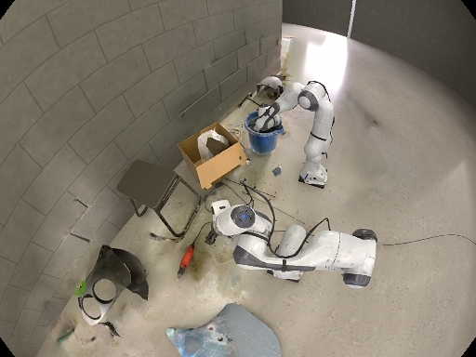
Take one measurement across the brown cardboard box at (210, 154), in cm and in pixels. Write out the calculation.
True size ≈ 40.1 cm
Edge pixels: (189, 169), (235, 138)
Size in pixels = √((235 - 189)² + (169 - 138)²) = 55 px
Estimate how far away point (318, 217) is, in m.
1.252
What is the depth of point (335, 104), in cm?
192.9
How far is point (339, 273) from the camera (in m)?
1.022
